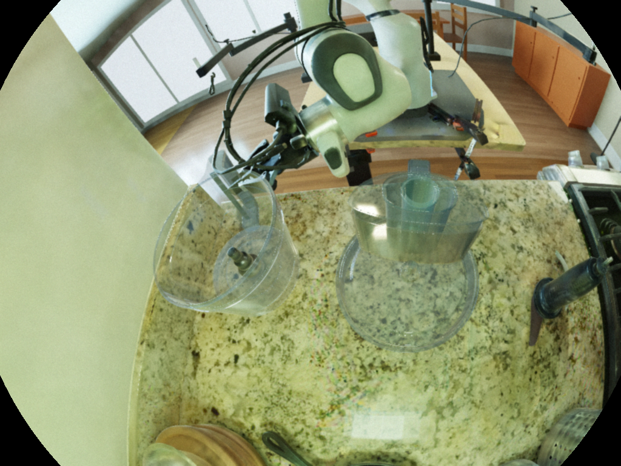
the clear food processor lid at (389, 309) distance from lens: 26.6 centimetres
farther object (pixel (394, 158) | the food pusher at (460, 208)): pixel (394, 158)
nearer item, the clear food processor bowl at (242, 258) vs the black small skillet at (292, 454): the black small skillet
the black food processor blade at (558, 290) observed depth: 17.7 centimetres
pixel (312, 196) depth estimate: 44.3 centimetres
